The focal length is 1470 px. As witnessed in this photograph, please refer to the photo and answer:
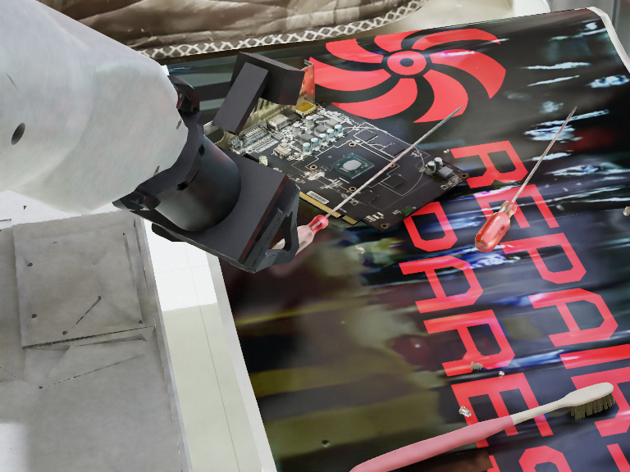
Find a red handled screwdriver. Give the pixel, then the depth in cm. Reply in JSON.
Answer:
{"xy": [488, 239], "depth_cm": 107.7}

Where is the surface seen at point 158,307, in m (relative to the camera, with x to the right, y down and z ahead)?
(-0.110, 0.051, 1.032)

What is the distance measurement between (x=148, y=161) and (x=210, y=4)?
2.995 ft

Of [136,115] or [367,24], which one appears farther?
[367,24]

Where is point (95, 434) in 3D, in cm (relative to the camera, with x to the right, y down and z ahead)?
(-14.0, 12.7, 93.3)

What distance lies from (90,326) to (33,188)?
1.048 ft

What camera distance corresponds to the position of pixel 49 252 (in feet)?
3.56

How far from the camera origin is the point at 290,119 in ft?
4.02

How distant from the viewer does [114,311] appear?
1032 millimetres

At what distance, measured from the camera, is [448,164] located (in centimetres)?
116.7

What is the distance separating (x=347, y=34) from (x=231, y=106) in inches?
31.30

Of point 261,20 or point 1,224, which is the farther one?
point 261,20

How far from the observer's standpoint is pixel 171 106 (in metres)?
0.81

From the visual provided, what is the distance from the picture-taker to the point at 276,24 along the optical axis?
1733 millimetres

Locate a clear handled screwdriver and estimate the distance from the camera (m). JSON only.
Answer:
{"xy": [308, 233], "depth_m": 1.090}

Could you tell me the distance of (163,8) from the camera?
169.9 cm

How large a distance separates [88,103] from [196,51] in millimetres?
1041

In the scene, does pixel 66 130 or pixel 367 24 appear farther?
pixel 367 24

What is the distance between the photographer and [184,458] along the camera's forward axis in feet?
2.99
